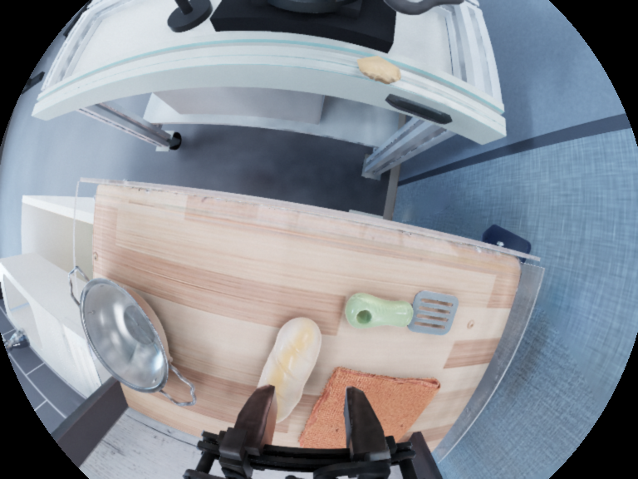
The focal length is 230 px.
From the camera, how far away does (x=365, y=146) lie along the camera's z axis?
64.8 cm

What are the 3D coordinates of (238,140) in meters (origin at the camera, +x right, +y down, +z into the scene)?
(-0.247, -0.303, 0.624)

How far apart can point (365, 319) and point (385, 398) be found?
0.086 metres

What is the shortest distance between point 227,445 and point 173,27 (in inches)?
14.44

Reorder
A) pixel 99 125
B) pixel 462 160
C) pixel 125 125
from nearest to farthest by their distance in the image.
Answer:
pixel 462 160
pixel 125 125
pixel 99 125

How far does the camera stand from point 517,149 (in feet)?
0.616

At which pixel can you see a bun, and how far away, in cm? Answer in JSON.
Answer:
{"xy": [291, 341], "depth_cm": 12.4}

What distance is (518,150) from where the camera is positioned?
0.612ft

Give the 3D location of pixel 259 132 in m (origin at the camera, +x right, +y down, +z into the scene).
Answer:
(-0.180, -0.323, 0.625)

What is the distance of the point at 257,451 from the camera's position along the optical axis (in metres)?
0.065

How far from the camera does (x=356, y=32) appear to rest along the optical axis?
4.78 inches

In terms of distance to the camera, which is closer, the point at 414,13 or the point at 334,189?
the point at 414,13

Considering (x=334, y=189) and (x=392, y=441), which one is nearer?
(x=392, y=441)

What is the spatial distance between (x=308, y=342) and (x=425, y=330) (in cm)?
8.9

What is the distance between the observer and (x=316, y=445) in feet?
0.500

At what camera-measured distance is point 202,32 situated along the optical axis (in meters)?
0.159

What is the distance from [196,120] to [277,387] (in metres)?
0.550

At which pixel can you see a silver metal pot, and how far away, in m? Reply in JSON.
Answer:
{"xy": [147, 363], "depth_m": 0.136}

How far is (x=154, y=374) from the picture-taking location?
0.425 feet
